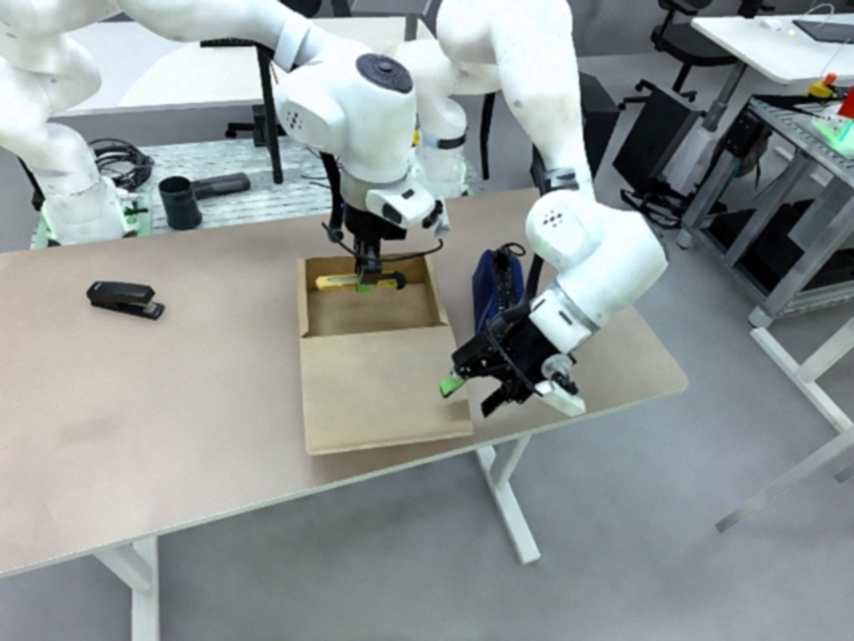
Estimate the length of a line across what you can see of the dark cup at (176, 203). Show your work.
Real size ≈ 7.6 cm
Opposite edges: (164, 208), (195, 197)
Size in the image = √((195 - 164)² + (208 - 197)²) = 33 px
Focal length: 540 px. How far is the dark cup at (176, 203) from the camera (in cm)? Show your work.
Depth = focal length × real size / size in the image = 540 × 7.6 / 33 = 124.4 cm
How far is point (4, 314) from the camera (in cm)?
90.0
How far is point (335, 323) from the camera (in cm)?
95.5
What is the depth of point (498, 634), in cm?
144.5
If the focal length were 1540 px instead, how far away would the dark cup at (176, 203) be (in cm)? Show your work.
Depth = focal length × real size / size in the image = 1540 × 7.6 / 33 = 354.7 cm
